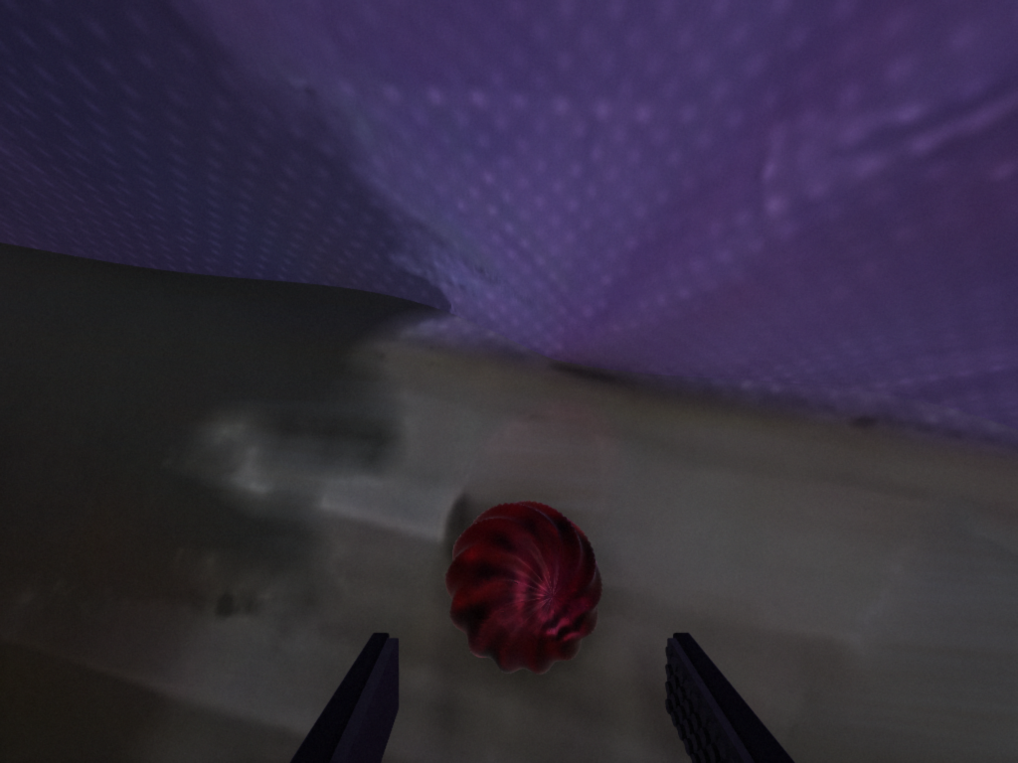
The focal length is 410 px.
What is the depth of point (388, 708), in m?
0.104
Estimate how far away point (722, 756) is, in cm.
8.3
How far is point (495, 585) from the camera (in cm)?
13.8
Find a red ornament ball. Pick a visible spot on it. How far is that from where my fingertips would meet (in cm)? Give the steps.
Where the fingertips would meet: pixel (529, 643), depth ≈ 12.7 cm
Red ornament ball: pixel (516, 551), depth ≈ 14.2 cm
Ahead = object depth - fingertip depth = 14.2 - 12.7 = 1.5 cm
Right of the fingertips ≈ -0.4 cm
Down from the fingertips ≈ -2.2 cm
Total distance = √(ahead² + right² + down²) = √(1.5² + (-0.4)² + (-2.2)²) = 2.7 cm
